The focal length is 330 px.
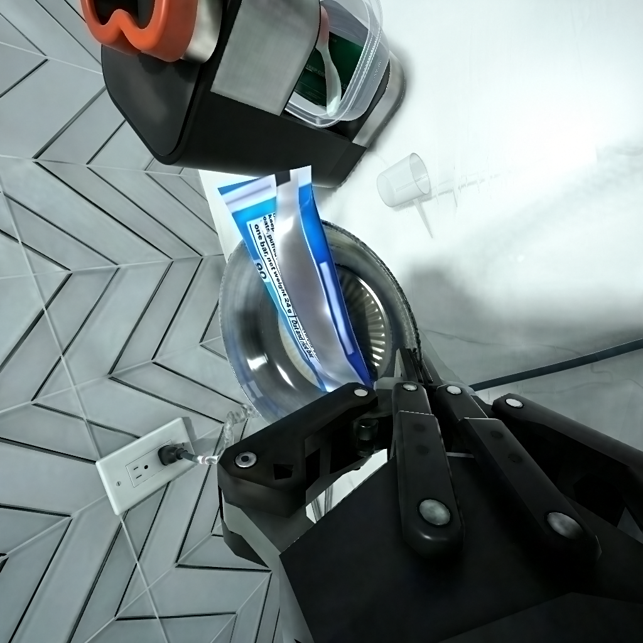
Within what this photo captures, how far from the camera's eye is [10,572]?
364mm

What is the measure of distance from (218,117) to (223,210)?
0.38 meters

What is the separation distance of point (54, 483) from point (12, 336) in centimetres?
18.2

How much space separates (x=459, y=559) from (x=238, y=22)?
0.963 feet

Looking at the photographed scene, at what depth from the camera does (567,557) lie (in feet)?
0.20

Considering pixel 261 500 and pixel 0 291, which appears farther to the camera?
pixel 0 291

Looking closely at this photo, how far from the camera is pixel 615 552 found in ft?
0.22

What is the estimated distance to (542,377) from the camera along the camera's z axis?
0.38 metres

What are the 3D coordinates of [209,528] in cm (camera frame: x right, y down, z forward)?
(-18.3, 33.8, 54.4)

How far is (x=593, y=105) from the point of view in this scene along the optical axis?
30.5 cm

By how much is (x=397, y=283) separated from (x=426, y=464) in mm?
78

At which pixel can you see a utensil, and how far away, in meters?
(334, 80), 0.336 meters

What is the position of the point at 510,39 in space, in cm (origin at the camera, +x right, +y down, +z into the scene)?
(18.5, -27.6, 32.7)

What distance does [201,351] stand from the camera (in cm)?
58.1

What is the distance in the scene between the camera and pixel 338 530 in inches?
2.77

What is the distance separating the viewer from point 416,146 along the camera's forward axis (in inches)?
15.76

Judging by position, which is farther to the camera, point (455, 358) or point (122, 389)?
point (122, 389)

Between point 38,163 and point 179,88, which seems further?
point 38,163
